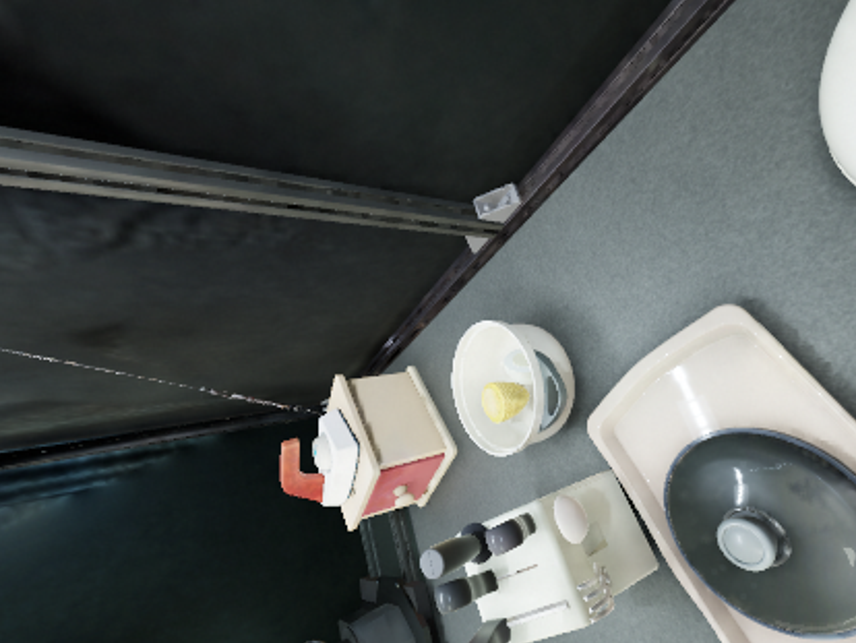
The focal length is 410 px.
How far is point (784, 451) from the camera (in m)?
0.216
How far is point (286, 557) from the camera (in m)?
0.716
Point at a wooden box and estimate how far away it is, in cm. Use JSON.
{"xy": [400, 455], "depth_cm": 47.8}
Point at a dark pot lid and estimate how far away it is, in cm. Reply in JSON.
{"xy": [784, 542], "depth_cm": 21.4}
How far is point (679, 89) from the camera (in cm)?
25.8
